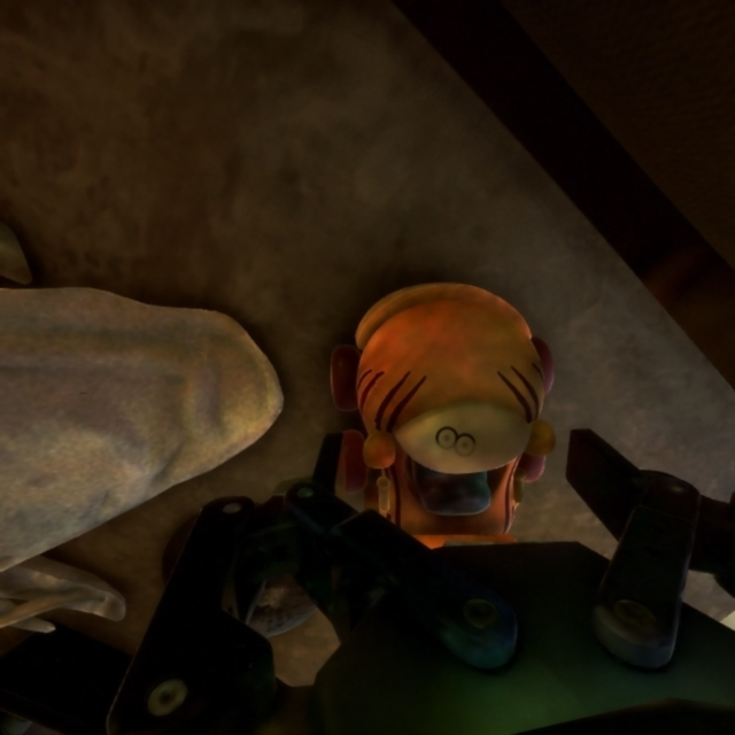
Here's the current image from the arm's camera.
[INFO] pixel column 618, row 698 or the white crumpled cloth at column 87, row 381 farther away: The white crumpled cloth at column 87, row 381.
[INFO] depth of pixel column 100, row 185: 0.177 m.
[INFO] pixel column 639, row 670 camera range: 0.066 m.
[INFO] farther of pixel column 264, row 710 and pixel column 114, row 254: Pixel column 114, row 254.
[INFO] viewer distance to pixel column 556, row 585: 0.084 m.
